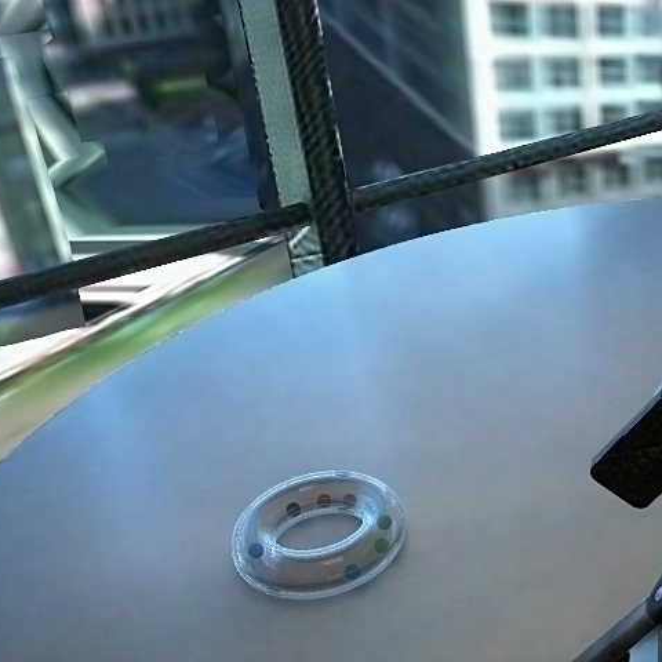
Operator: How wide should I open the fingers to get around the clear ring, in metres? Number only.
Robot: 0.081
Operator: Tell me how far into the scene the clear ring sits, measured from the camera. (in metres) Number only.
Robot: 0.445
